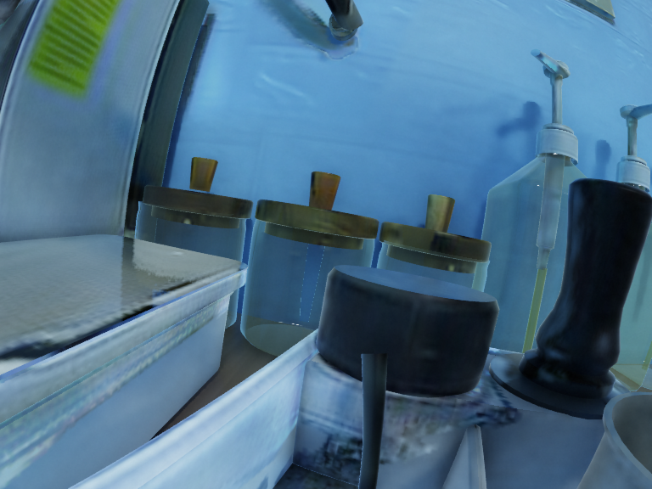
The black coffee leveller at (420, 333) has a depth from the camera of 3.6 in.
The jar lid at (239, 208) sits 9.3 in from the camera.
From where the picture was taken, the spot at pixel (157, 44) is about 8.1 in away.
The segment joining the spot at pixel (157, 44) and the black coffee leveller at (420, 333) has a length of 10.7 in.
The difference in camera distance, the spot at pixel (126, 149) minus the spot at pixel (129, 379), is 4.8 in.
The camera is separated from the black tamper at (596, 221) by 3.4 in.
The z-distance from the camera to the spot at pixel (39, 53) is 4.2 in.
The z-distance from the camera to the spot at pixel (122, 87) is 7.3 in.
